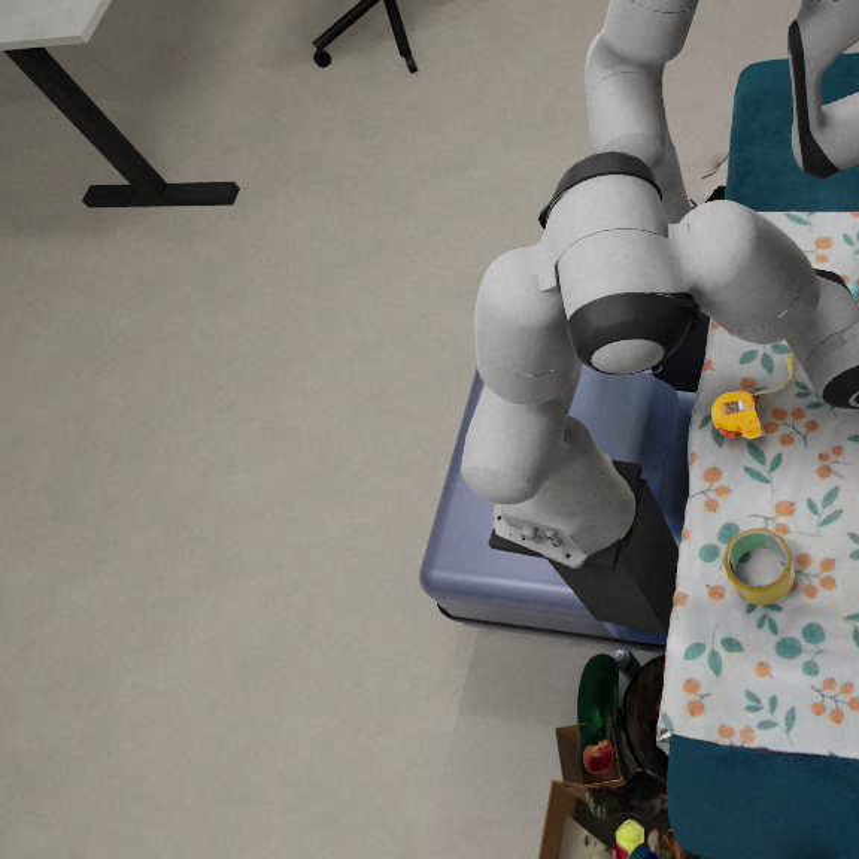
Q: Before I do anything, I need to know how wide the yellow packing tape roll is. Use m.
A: 0.09
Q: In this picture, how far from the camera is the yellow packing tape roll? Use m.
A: 1.33
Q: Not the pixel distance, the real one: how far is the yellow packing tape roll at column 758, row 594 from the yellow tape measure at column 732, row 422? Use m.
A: 0.28
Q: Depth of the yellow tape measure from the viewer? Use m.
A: 1.47
